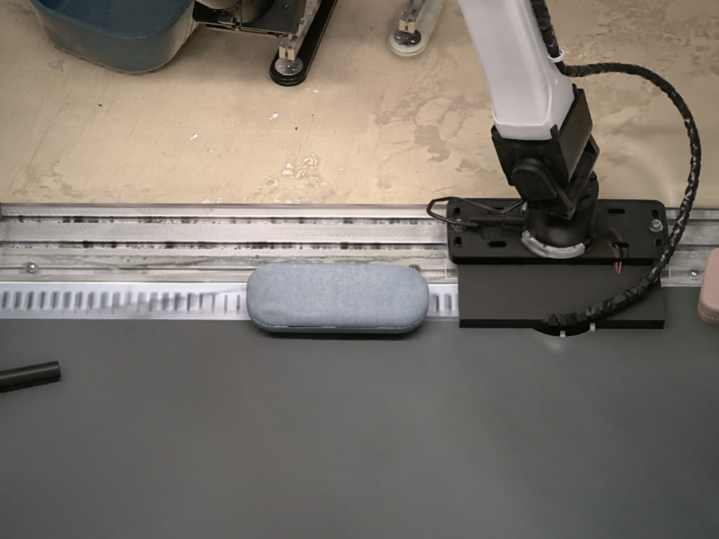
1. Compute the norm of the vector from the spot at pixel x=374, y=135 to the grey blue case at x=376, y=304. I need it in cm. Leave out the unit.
23
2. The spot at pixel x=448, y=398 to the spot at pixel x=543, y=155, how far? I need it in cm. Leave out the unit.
22
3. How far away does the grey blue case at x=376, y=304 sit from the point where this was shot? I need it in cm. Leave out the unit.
169
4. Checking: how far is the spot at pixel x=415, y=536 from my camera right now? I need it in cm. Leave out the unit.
159
